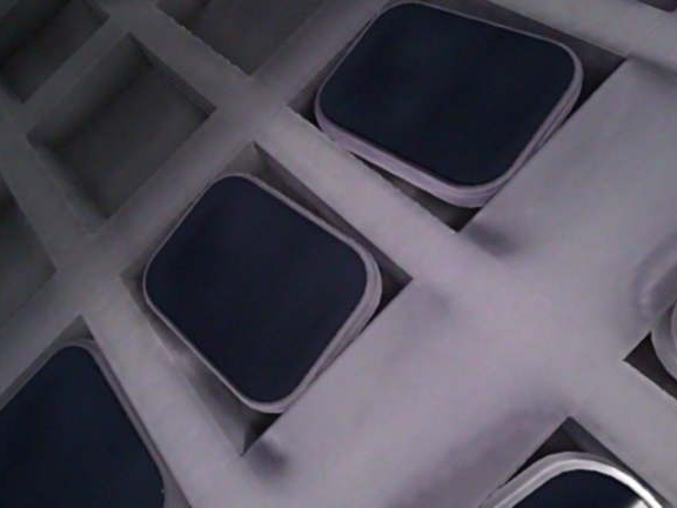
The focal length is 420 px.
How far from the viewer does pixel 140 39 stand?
0.395 ft

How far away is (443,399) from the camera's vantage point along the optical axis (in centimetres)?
6.8

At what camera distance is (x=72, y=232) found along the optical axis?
102mm

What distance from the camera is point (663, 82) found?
2.95 inches

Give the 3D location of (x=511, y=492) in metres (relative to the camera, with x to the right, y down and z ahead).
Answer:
(0.025, 0.034, 0.062)

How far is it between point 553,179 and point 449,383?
3.9 cm

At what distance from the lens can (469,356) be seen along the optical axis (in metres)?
0.069

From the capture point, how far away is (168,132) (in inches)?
4.71

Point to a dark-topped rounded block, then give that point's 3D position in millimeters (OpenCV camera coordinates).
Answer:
(496, 109), at (30, -27, 81)

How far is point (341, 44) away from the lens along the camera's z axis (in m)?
0.098

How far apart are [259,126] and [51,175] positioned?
0.063 m

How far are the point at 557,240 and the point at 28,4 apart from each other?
193mm

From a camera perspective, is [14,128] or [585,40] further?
[14,128]

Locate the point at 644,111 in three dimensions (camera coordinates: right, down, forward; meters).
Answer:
(0.052, -0.024, 0.074)

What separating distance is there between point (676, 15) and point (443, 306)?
0.067m

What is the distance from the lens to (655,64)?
0.076m

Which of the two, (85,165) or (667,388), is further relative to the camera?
(85,165)
